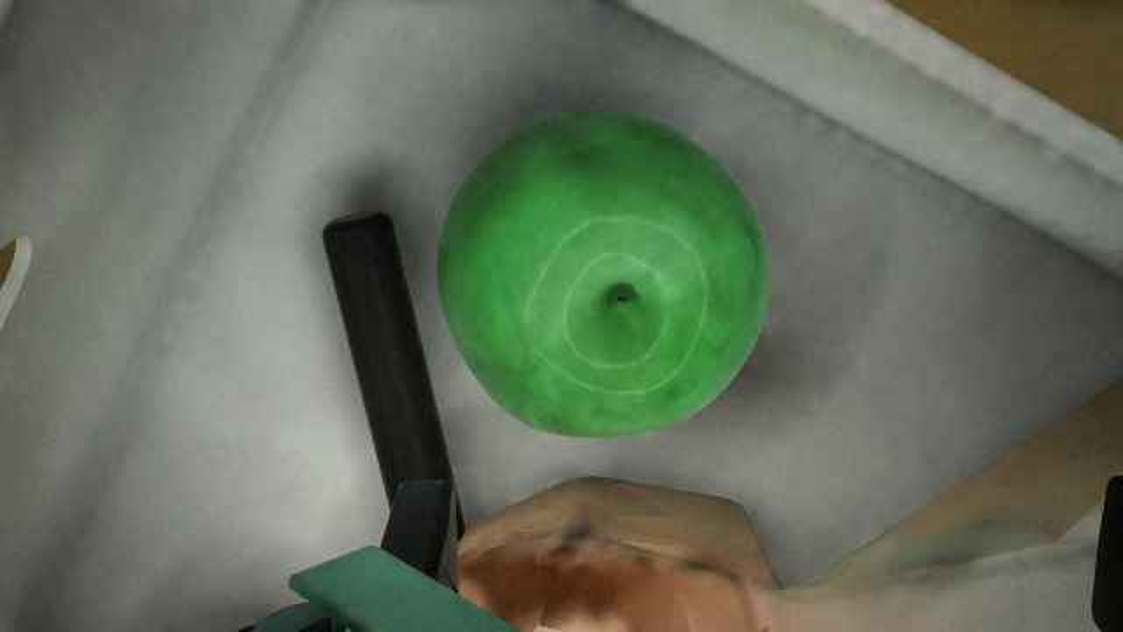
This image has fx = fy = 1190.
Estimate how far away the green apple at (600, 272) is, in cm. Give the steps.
Actual size ≈ 7.5 cm
Opposite edges: (437, 272), (770, 272)
Apparent size = 770 − 437 = 333 px
Distance from the camera = focal length × actual size ÷ apparent size = 1190 × 7.5 ÷ 333 = 26.8 cm
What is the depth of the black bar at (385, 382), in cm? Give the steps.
Actual size ≈ 1.9 cm
Opposite edges: (359, 389), (429, 371)
Apparent size = √((429 − 359)² + (389 − 371)²) = 72 px
Distance from the camera = focal length × actual size ÷ apparent size = 1190 × 1.9 ÷ 72 = 31.4 cm
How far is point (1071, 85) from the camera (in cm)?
31.6
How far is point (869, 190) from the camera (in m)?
0.321
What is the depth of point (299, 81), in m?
0.310
